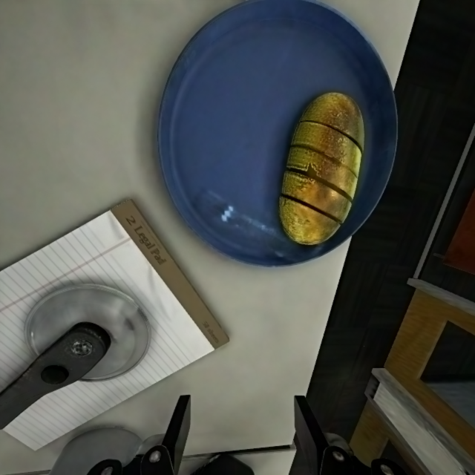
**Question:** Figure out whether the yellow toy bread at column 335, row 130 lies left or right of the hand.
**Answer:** right

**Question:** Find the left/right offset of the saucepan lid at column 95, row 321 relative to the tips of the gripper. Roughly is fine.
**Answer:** left: 16 centimetres

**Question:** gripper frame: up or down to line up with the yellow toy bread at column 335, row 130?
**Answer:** up

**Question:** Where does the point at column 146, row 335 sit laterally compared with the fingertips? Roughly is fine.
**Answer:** left: 11 centimetres

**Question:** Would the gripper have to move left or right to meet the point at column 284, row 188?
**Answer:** right

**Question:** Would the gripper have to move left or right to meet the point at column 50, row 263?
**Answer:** left

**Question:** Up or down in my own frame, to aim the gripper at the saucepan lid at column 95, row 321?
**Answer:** up

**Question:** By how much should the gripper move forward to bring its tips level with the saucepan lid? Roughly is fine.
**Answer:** 7 centimetres

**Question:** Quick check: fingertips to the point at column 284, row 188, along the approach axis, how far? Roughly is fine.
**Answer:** 6 centimetres

